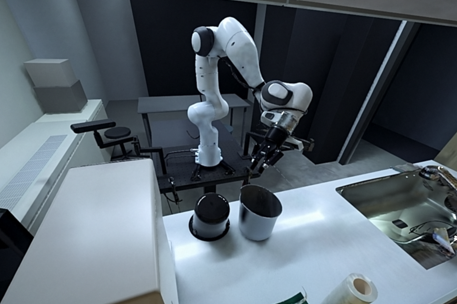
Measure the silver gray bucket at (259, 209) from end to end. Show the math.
Actual size ≈ 21.2 cm
Edges: (259, 240), (261, 186)
Apparent size = √((261 - 259)² + (240 - 186)²) = 54 px
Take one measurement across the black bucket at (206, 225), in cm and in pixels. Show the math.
Actual size ≈ 19.0 cm
Edges: (209, 193), (209, 241)
Apparent size = 241 - 193 = 48 px
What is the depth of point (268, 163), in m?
0.66
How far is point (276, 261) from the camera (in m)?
0.68
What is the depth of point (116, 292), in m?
0.23
